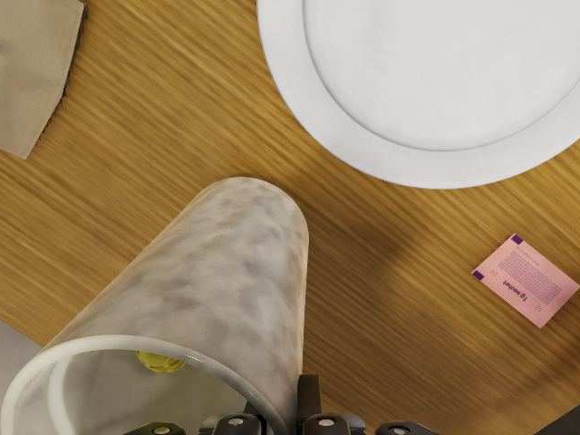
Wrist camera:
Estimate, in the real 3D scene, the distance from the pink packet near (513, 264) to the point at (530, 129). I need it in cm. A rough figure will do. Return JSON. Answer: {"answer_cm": 8}
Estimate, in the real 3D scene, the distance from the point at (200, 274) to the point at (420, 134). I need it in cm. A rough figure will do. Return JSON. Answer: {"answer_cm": 15}
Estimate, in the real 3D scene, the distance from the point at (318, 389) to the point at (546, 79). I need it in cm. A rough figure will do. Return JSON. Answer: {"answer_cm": 19}
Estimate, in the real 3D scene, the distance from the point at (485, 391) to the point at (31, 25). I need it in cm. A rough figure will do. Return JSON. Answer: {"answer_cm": 34}
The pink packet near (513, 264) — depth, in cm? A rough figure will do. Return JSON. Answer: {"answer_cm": 33}
